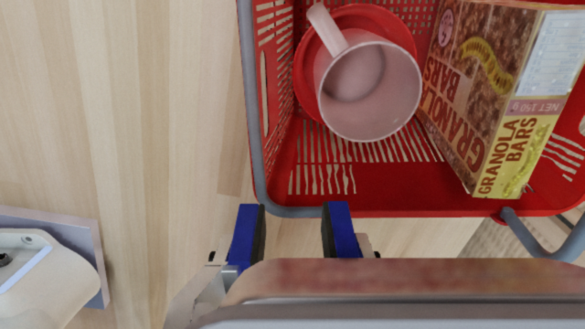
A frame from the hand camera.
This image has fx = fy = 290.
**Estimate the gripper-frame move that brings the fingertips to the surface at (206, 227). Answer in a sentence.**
The move that takes the tool tip to the surface at (206, 227), in its own frame, is 13.1 cm left, 21.5 cm down and 22.5 cm forward.

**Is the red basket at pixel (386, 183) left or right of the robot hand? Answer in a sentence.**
To reach the red basket at pixel (386, 183), the hand has to go right.

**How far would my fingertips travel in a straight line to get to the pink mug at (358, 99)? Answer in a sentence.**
Measured from the fingertips, the pink mug is 22.2 cm away.

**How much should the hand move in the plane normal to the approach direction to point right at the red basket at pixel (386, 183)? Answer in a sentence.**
The in-plane displacement from the gripper axis to the red basket at pixel (386, 183) amounts to 8.7 cm right and 6.0 cm down.

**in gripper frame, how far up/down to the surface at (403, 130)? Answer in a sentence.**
The up/down offset of the surface at (403, 130) from the tool axis, in the end effector's frame, is 4.2 cm down.

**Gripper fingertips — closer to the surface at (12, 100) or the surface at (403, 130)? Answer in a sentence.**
Comparing distances from the fingertips to the surface at (12, 100) and to the surface at (403, 130), the shorter one belongs to the surface at (403, 130).

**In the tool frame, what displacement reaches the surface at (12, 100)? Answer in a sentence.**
The TCP reaches the surface at (12, 100) after a tool-frame translation of 32.9 cm left, 1.8 cm down and 22.5 cm forward.

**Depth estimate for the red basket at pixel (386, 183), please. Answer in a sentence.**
Looking through the camera, the red basket at pixel (386, 183) is about 27.5 cm away.

